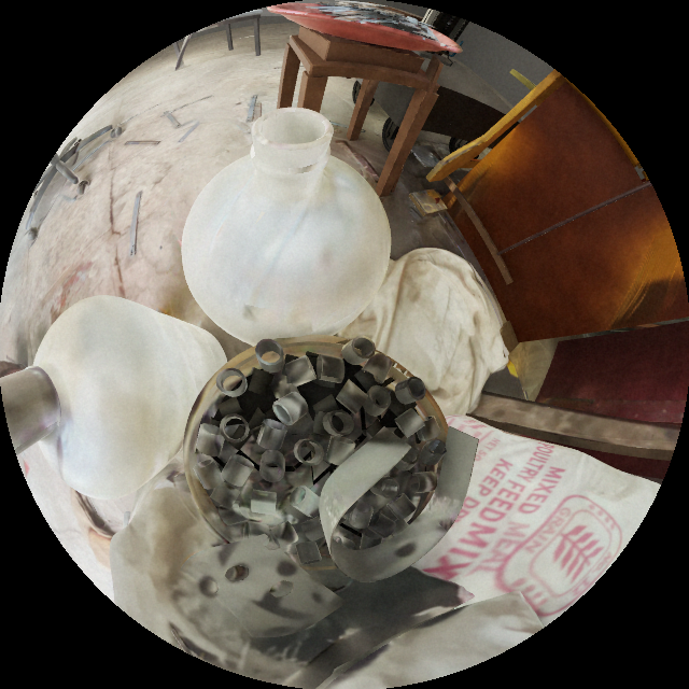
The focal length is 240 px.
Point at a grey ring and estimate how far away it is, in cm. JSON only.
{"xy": [295, 403], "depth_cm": 21.3}
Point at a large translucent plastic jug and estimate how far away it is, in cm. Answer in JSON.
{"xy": [124, 355], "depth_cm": 18.1}
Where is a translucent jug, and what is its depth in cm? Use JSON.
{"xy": [312, 265], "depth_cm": 19.5}
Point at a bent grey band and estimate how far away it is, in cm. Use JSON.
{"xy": [352, 480], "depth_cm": 16.8}
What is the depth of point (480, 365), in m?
0.647
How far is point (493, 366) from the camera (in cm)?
70.2
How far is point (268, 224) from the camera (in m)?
0.172
